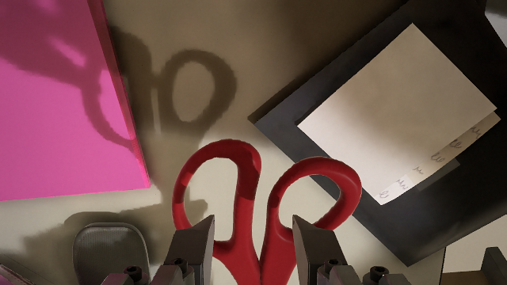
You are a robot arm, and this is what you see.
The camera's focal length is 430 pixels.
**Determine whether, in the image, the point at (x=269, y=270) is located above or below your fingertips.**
below

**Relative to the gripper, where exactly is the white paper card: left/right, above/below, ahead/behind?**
8 cm right, 5 cm up, 7 cm forward

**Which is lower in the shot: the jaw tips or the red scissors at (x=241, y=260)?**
the red scissors at (x=241, y=260)

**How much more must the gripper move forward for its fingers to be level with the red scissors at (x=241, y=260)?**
2 cm

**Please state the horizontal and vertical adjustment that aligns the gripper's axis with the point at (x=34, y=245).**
17 cm left, 7 cm down

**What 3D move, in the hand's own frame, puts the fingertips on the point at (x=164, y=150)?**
6 cm left, 1 cm up, 10 cm forward

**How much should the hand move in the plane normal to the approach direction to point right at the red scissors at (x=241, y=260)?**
1 cm left, 3 cm down

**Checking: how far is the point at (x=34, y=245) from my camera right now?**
33 cm

